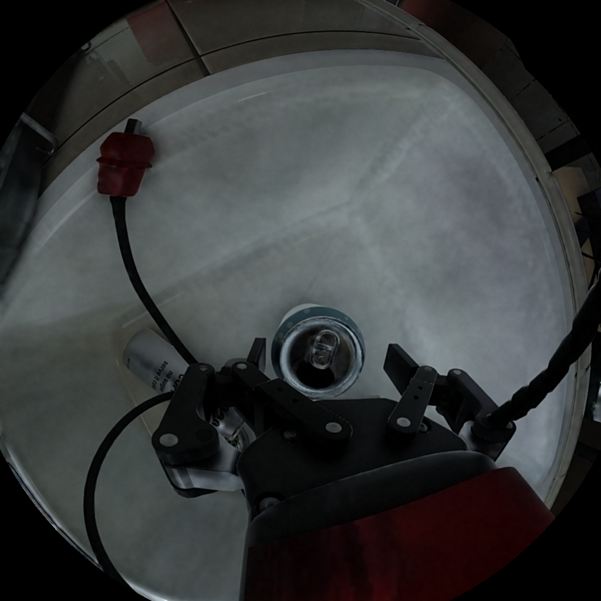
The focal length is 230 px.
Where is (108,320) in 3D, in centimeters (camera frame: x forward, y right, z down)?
(22.0, -24.1, 2.5)

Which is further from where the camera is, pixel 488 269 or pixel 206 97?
pixel 488 269

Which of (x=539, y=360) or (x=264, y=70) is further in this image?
(x=539, y=360)

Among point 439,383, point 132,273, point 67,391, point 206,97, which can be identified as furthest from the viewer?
point 67,391

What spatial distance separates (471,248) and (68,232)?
0.242 meters

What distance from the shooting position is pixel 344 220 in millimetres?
261

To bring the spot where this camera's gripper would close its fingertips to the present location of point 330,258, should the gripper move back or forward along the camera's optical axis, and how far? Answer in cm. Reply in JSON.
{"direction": "forward", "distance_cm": 9.5}

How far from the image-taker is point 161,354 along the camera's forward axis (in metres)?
0.210

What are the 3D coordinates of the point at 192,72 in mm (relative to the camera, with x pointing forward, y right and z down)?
(64, -52, -111)

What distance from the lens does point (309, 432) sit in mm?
64

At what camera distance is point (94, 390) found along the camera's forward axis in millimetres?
194

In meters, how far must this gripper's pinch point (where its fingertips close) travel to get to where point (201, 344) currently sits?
0.165

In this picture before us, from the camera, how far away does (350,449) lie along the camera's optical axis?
0.063 meters

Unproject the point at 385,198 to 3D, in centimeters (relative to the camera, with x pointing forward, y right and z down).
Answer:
(19.5, 8.1, -9.7)

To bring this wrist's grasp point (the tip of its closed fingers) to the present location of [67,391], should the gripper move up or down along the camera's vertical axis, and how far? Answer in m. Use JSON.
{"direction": "down", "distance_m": 0.069}

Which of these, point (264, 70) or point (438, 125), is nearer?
point (264, 70)

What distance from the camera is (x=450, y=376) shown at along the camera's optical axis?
0.105 meters

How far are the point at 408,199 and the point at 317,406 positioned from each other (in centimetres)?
17.5

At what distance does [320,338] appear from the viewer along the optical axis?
5.63 inches

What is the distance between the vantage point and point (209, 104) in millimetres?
63

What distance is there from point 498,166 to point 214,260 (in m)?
0.256

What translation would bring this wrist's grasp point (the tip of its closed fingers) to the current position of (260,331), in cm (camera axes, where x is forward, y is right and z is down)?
(9.4, -6.3, 0.0)

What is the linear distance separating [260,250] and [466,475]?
0.256 m

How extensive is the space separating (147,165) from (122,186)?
0.50 inches

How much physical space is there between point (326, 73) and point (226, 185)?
0.084m

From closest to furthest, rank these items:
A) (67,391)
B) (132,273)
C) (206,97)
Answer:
1. (206,97)
2. (132,273)
3. (67,391)

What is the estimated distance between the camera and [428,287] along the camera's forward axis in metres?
0.201
